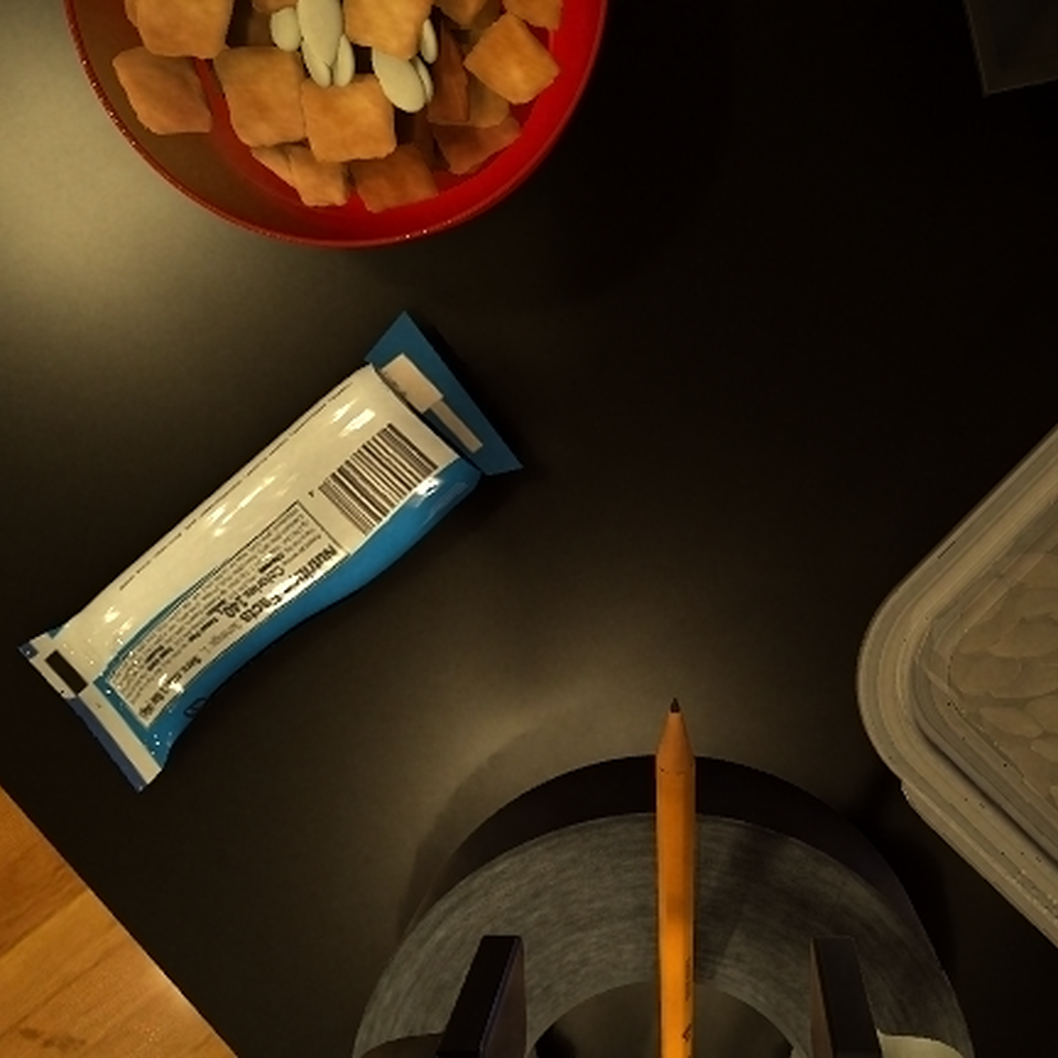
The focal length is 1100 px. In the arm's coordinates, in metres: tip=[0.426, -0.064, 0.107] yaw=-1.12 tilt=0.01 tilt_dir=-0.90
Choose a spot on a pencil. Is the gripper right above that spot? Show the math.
Pencil: at (679, 1020)
Spot straight below the gripper: (668, 883)
Offset right in the image ≈ 0.002 m
Offset up in the image ≈ -0.048 m
Image right, in the arm's axes = (cos(yaw), sin(yaw)) = (cos(-1.12), sin(-1.12)) = (0.436, -0.900)
Image up, in the arm's axes = (-sin(yaw), cos(yaw)) = (0.900, 0.436)
Move = offset right × image right + offset up × image up = 0.002 × (0.436, -0.900) + (-0.048) × (0.900, 0.436) = (-0.042, -0.023) m
Goal = tip + move = (0.426, -0.064) + (-0.042, -0.023) = (0.384, -0.087) m
Distance to move = √((-0.042)² + (-0.023)²) = 0.048 m
Lined up (within 0.02 m)? 0.048 ≥ 0.02, so no
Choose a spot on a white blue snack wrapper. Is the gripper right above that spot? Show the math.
White blue snack wrapper: at (162, 672)
Spot straight below the gripper: (668, 883)
Offset right in the image ≈ -0.134 m
Offset up in the image ≈ 0.029 m
Image right, in the arm's axes = (cos(yaw), sin(yaw)) = (cos(-1.12), sin(-1.12)) = (0.436, -0.900)
Image up, in the arm's axes = (-sin(yaw), cos(yaw)) = (0.900, 0.436)
Move = offset right × image right + offset up × image up = -0.134 × (0.436, -0.900) + 0.029 × (0.900, 0.436) = (-0.032, 0.133) m
Goal = tip + move = (0.426, -0.064) + (-0.032, 0.133) = (0.394, 0.069) m
Distance to move = √((-0.032)² + 0.133²) = 0.137 m
Lined up (within 0.02 m)? 0.137 ≥ 0.02, so no
